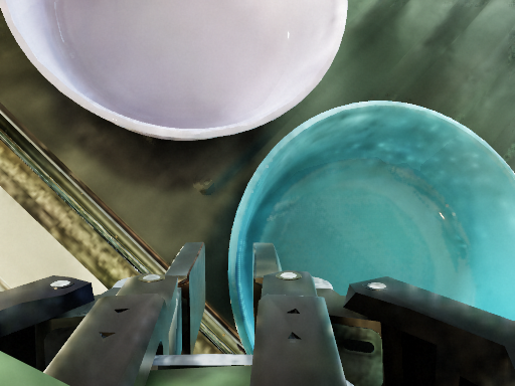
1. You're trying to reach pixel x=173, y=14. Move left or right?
Left
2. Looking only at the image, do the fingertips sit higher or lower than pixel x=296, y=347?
Higher
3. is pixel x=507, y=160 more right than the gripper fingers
Yes
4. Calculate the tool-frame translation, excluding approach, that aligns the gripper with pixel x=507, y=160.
0.125 m to the right, 0.030 m up
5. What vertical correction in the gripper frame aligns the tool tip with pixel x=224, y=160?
0.033 m up
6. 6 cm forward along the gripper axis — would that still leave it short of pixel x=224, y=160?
No
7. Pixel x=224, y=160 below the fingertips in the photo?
No
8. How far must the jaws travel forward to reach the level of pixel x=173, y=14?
0.058 m
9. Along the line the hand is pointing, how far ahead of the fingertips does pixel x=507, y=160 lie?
0.078 m
